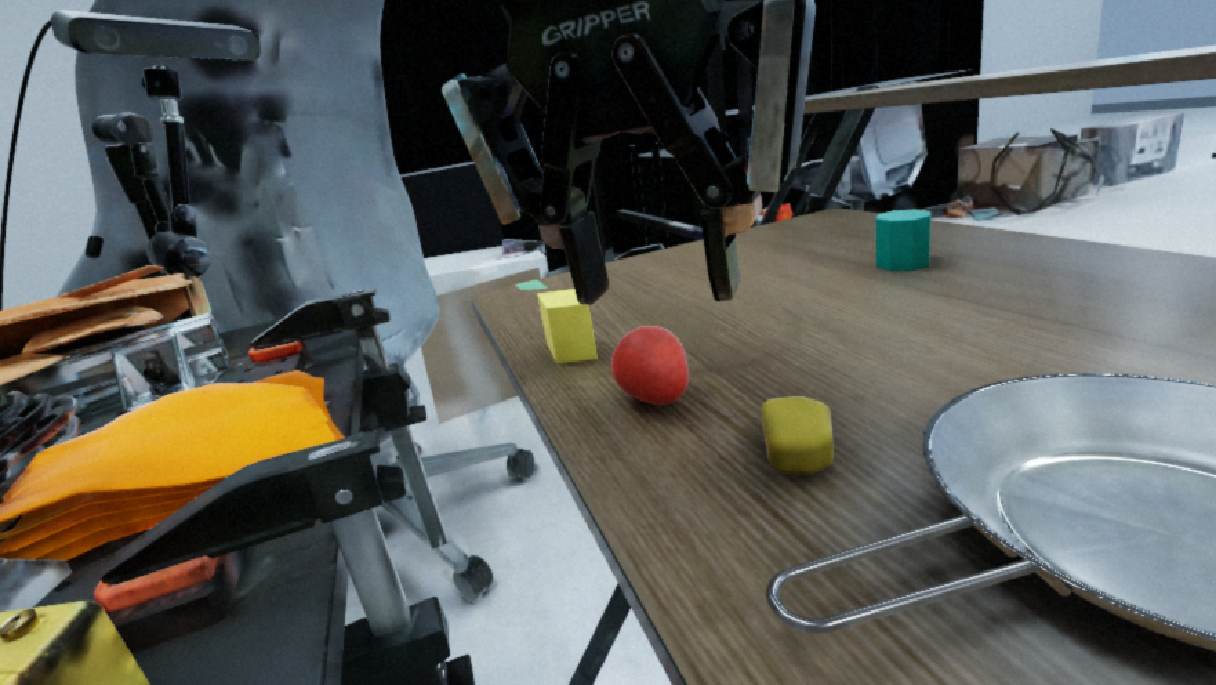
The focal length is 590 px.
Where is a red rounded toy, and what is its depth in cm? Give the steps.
Location: (657, 354)
Endpoints: (650, 325), (650, 402)
Apparent span = 402 - 325 = 77 px
True span ~ 4.1 cm
Depth = focal length * true span / apparent span = 590 * 4.1 / 77 = 31.4 cm
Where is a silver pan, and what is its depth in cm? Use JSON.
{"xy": [1057, 464], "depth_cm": 22.3}
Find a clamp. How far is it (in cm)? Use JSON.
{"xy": [187, 543], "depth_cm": 21.7}
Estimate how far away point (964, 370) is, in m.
0.30
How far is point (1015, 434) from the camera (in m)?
0.23
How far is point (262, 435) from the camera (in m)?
0.29
